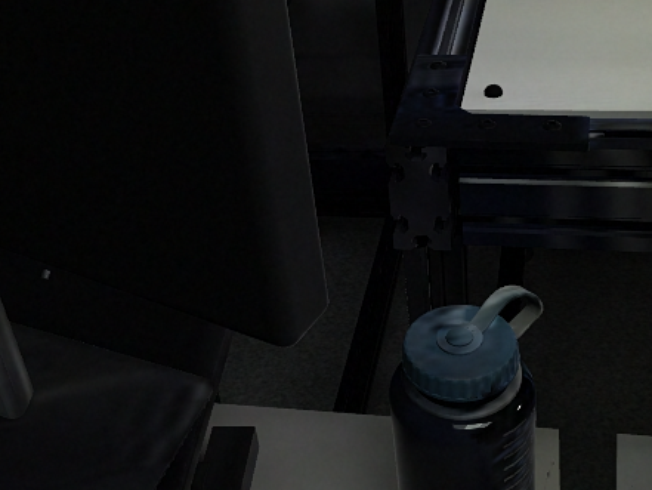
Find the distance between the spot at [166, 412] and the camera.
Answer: 22.8 in
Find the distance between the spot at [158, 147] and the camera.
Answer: 12.8 in
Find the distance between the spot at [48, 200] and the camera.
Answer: 14.9 in
